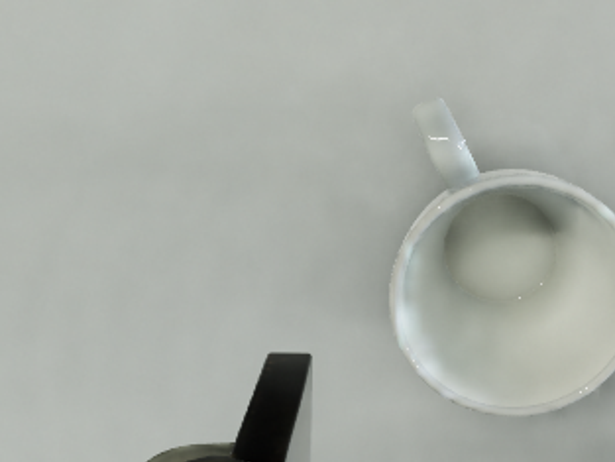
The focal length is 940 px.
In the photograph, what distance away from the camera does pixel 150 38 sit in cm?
26.8

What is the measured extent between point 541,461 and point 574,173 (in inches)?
3.68

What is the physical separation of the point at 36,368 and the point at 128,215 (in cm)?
5.8

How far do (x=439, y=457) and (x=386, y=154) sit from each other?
0.099 meters

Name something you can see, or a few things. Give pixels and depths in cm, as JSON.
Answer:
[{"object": "white cup", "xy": [527, 288], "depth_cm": 27.1}]

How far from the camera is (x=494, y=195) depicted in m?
0.264

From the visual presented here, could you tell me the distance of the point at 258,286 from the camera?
0.936ft

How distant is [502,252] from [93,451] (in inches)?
5.62

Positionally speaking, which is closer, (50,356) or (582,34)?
(582,34)

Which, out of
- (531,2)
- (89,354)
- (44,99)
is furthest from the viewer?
(89,354)

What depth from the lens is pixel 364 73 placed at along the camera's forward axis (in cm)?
26.4

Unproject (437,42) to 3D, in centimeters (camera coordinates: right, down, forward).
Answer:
(3.6, -5.3, 26.0)

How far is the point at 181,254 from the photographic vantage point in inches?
11.21

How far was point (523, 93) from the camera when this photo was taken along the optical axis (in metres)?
0.261

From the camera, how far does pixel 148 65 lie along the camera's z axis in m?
0.270

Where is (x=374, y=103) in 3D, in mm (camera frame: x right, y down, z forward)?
(19, -36, 266)

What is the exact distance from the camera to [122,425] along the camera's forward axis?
0.992 ft
